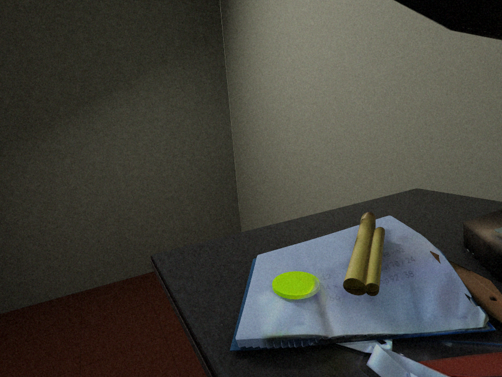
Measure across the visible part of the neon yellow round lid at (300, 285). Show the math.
True size ≈ 6.9 cm
Endpoints: (272, 285), (319, 285)
Size in the image = 319 - 272 = 47 px
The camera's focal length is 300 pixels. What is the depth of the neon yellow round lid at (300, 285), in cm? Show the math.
Distance = focal length × true size / size in the image = 300 × 6.9 / 47 = 44.0 cm
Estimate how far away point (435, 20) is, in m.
0.169
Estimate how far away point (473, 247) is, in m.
0.580
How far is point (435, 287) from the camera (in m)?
0.417
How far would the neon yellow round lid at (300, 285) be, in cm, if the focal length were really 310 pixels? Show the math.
Distance = focal length × true size / size in the image = 310 × 6.9 / 47 = 45.5 cm
